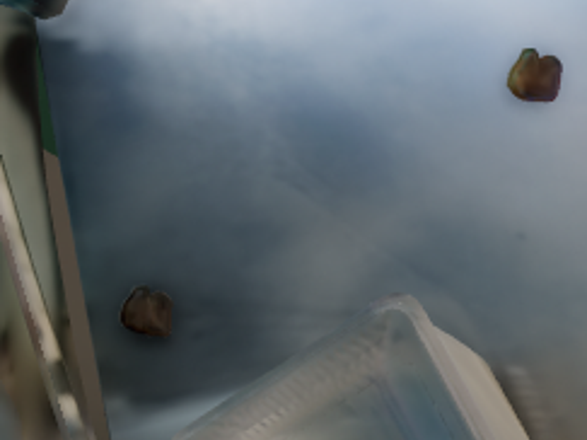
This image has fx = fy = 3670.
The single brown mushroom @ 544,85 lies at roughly 2.3 m from the camera.
